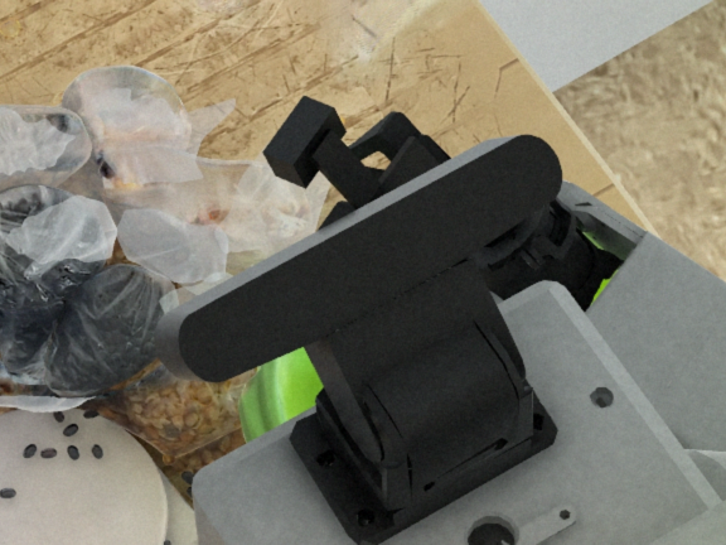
Relative to the camera, the spot at (x=434, y=152) sits at a depth of 2.24 metres.
The nearer to the camera, of the spot at (x=377, y=318) and the spot at (x=651, y=205), is the spot at (x=377, y=318).
The spot at (x=259, y=461) appears at a camera distance of 1.60 metres.
The spot at (x=528, y=245) has a depth from the camera of 2.07 metres.
The direct distance between the spot at (x=92, y=405) and the spot at (x=259, y=461) works out to 0.81 metres.
The spot at (x=624, y=86) is at a depth of 3.45 metres.
From the viewpoint of this photo, the spot at (x=92, y=405) is 2.40 metres away.
